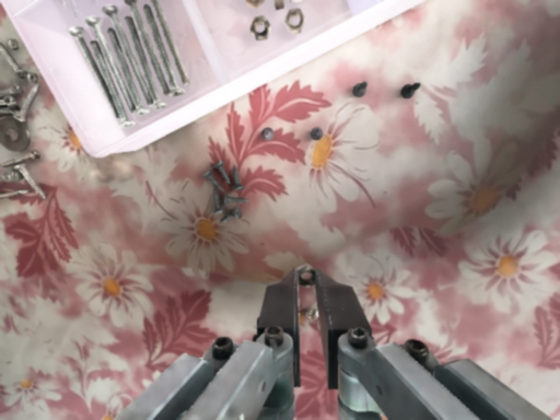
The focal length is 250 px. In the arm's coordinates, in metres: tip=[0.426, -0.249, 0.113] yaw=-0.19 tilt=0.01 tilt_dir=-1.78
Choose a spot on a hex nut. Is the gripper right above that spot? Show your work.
Hex nut: at (287, 22)
Spot straight below the gripper: (303, 247)
Error right in the image ≈ -0.008 m
Error up in the image ≈ 0.135 m
Image right, in the arm's axes = (cos(yaw), sin(yaw)) = (cos(-0.19), sin(-0.19)) = (0.982, -0.189)
Image up, in the arm's axes = (-sin(yaw), cos(yaw)) = (0.189, 0.982)
Move = error right · image right + error up · image up = -0.008 · (0.982, -0.189) + 0.135 · (0.189, 0.982) = (0.018, 0.134) m
Target = tip + move = (0.426, -0.249) + (0.018, 0.134) = (0.444, -0.115) m
Length of the move = √(0.018² + 0.134²) = 0.135 m
Lined up (within 0.02 m)? 0.135 ≥ 0.02, so no
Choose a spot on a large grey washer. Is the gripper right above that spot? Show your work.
Large grey washer: at (23, 137)
Spot straight below the gripper: (303, 247)
Error right in the image ≈ -0.186 m
Error up in the image ≈ 0.080 m
Image right, in the arm's axes = (cos(yaw), sin(yaw)) = (cos(-0.19), sin(-0.19)) = (0.982, -0.189)
Image up, in the arm's axes = (-sin(yaw), cos(yaw)) = (0.189, 0.982)
Move = error right · image right + error up · image up = -0.186 · (0.982, -0.189) + 0.080 · (0.189, 0.982) = (-0.168, 0.114) m
Target = tip + move = (0.426, -0.249) + (-0.168, 0.114) = (0.258, -0.135) m
Length of the move = √((-0.168)² + 0.114²) = 0.203 m
Lined up (within 0.02 m)? 0.203 ≥ 0.02, so no
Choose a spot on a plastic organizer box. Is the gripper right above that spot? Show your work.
Plastic organizer box: at (220, 51)
Spot straight below the gripper: (303, 247)
Error right in the image ≈ -0.047 m
Error up in the image ≈ 0.124 m
Image right, in the arm's axes = (cos(yaw), sin(yaw)) = (cos(-0.19), sin(-0.19)) = (0.982, -0.189)
Image up, in the arm's axes = (-sin(yaw), cos(yaw)) = (0.189, 0.982)
Move = error right · image right + error up · image up = -0.047 · (0.982, -0.189) + 0.124 · (0.189, 0.982) = (-0.023, 0.131) m
Target = tip + move = (0.426, -0.249) + (-0.023, 0.131) = (0.403, -0.118) m
Length of the move = √((-0.023)² + 0.131²) = 0.133 m
Lined up (within 0.02 m)? 0.133 ≥ 0.02, so no
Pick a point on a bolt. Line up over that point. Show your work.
Bolt: at (129, 80)
Spot straight below the gripper: (303, 247)
Error right in the image ≈ -0.103 m
Error up in the image ≈ 0.110 m
Image right, in the arm's axes = (cos(yaw), sin(yaw)) = (cos(-0.19), sin(-0.19)) = (0.982, -0.189)
Image up, in the arm's axes = (-sin(yaw), cos(yaw)) = (0.189, 0.982)
Move = error right · image right + error up · image up = -0.103 · (0.982, -0.189) + 0.110 · (0.189, 0.982) = (-0.080, 0.127) m
Target = tip + move = (0.426, -0.249) + (-0.080, 0.127) = (0.346, -0.122) m
Length of the move = √((-0.080)² + 0.127²) = 0.150 m
Lined up already (within 0.02 m)? 0.150 ≥ 0.02, so no
